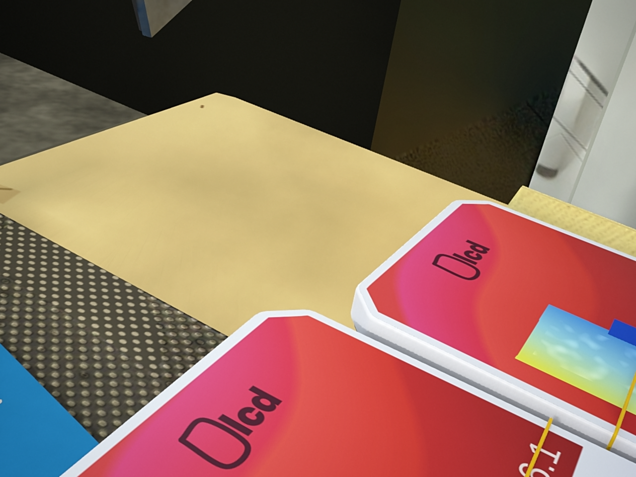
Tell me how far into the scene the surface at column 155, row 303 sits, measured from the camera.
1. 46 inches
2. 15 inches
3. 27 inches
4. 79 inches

2. 15 inches

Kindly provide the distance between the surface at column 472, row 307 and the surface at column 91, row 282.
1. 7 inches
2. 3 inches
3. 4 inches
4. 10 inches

4. 10 inches

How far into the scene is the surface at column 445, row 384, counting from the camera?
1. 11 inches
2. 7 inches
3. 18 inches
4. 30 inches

2. 7 inches

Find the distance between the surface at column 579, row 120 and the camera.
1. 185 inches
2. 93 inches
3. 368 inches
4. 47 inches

4. 47 inches

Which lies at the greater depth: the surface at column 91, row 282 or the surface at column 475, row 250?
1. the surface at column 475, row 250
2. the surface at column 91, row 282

2. the surface at column 91, row 282

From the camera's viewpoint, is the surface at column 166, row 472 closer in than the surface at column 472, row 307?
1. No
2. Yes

2. Yes

